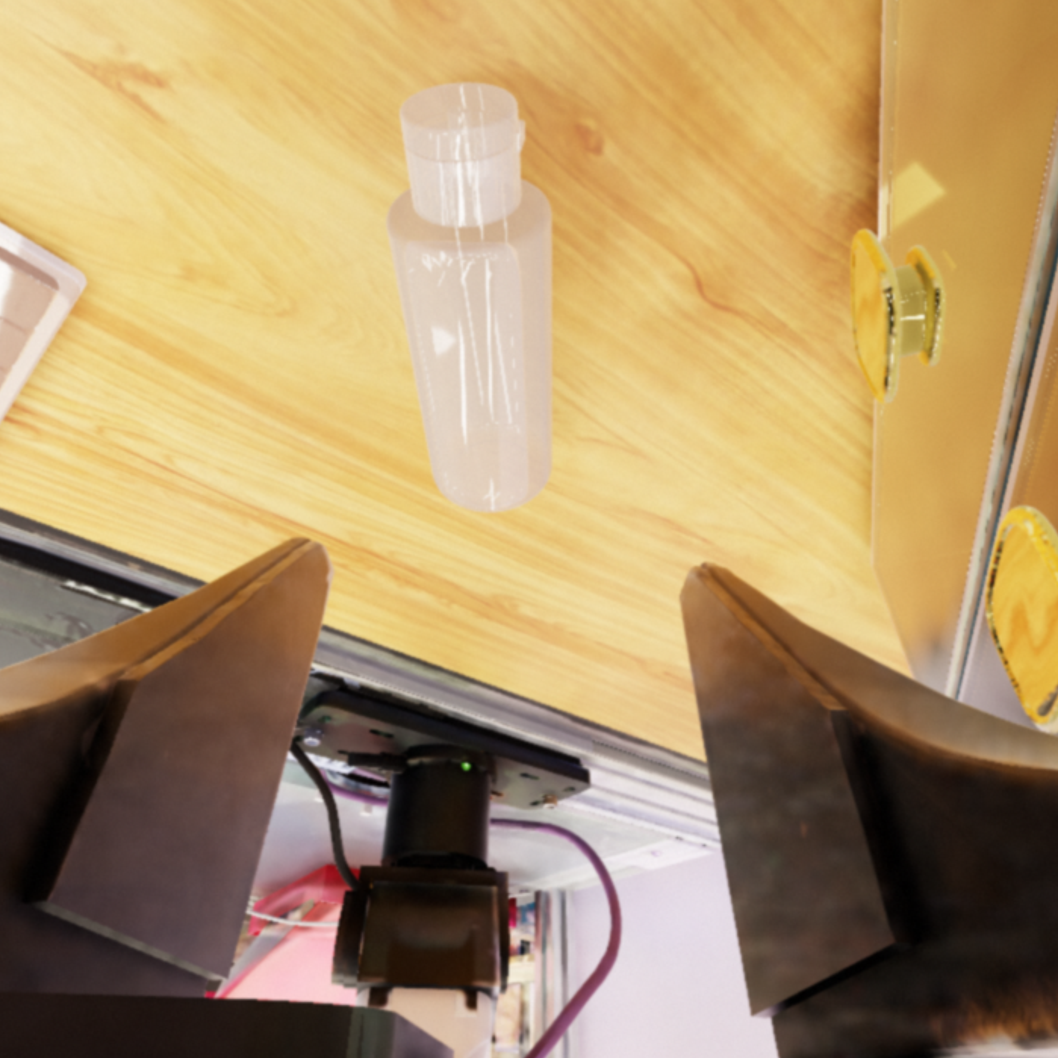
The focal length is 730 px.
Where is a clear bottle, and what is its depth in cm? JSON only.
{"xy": [448, 304], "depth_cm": 17.5}
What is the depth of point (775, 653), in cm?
9.7
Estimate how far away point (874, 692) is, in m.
0.083
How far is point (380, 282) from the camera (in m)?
0.216
